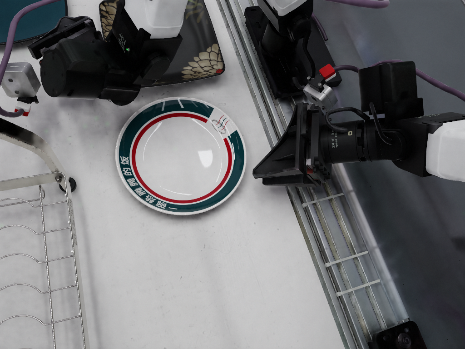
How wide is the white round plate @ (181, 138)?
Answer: 20.5 centimeters
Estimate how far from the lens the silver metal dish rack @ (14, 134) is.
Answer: 43.3 centimeters
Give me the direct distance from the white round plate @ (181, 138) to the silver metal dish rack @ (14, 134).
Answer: 27.0 centimeters
